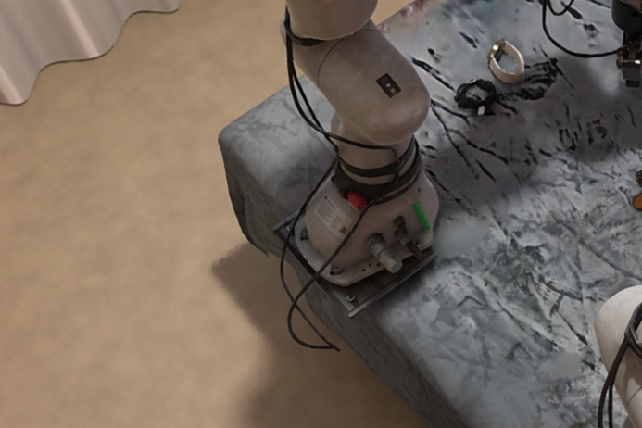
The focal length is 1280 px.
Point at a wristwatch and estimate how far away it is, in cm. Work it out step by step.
Location: (520, 65)
Edges: (492, 48), (523, 79)
Size in pixels = √((523 − 492)² + (79 − 48)²) = 44 px
True size ≈ 7.2 cm
Distance from the camera = focal length × true size ÷ size in pixels = 1280 × 7.2 ÷ 44 = 209.5 cm
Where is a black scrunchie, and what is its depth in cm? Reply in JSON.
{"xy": [486, 85], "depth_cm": 208.8}
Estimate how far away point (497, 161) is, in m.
2.024
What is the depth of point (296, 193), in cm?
202.9
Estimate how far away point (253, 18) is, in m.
2.906
